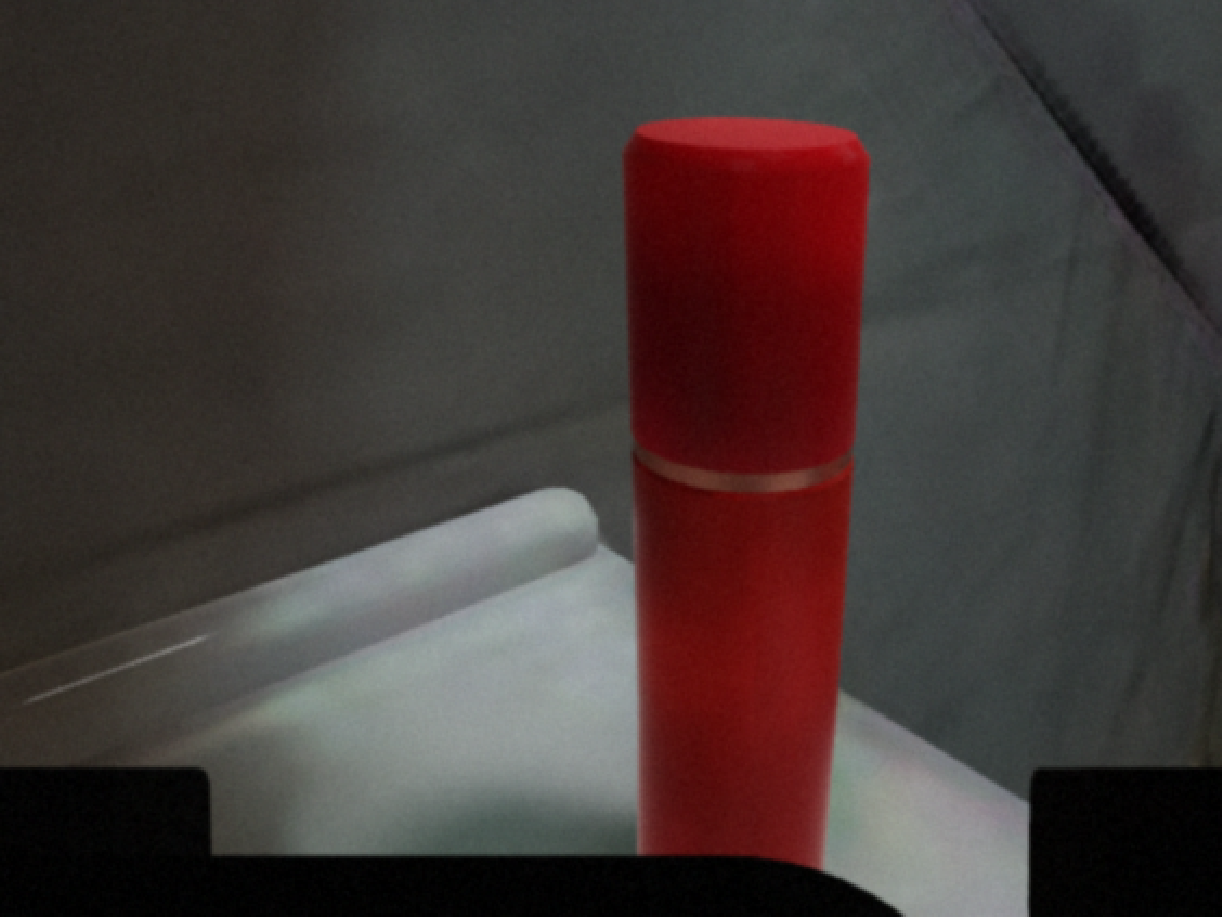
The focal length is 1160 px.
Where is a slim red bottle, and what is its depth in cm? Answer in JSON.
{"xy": [722, 755], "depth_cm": 18.4}
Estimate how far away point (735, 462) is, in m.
0.165
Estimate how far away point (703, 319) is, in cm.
15.9
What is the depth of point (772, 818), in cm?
19.0
